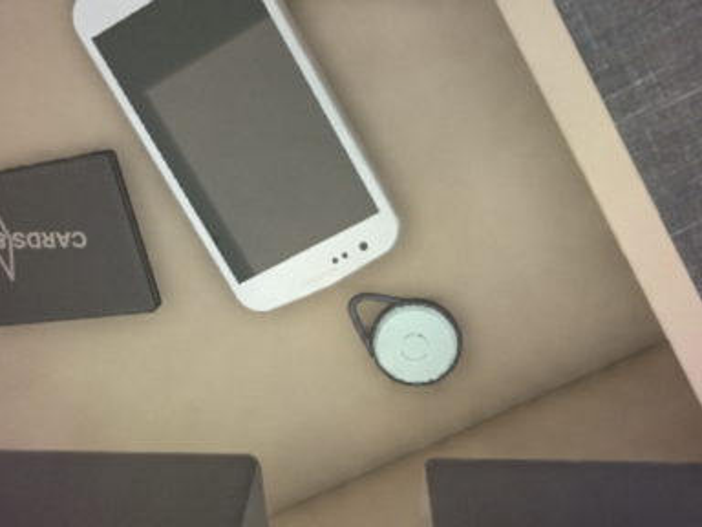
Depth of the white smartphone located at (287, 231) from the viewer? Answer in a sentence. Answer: Seen from the camera, the white smartphone located at (287, 231) lies at a depth of 336 mm.
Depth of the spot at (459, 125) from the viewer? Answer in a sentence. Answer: Seen from the camera, the spot at (459, 125) lies at a depth of 326 mm.
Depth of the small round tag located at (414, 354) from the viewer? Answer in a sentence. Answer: Seen from the camera, the small round tag located at (414, 354) lies at a depth of 345 mm.
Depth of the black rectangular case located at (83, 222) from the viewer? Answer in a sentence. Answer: Seen from the camera, the black rectangular case located at (83, 222) lies at a depth of 347 mm.
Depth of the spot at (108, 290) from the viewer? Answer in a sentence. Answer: Seen from the camera, the spot at (108, 290) lies at a depth of 354 mm.
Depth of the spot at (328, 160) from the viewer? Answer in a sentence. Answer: Seen from the camera, the spot at (328, 160) lies at a depth of 326 mm.
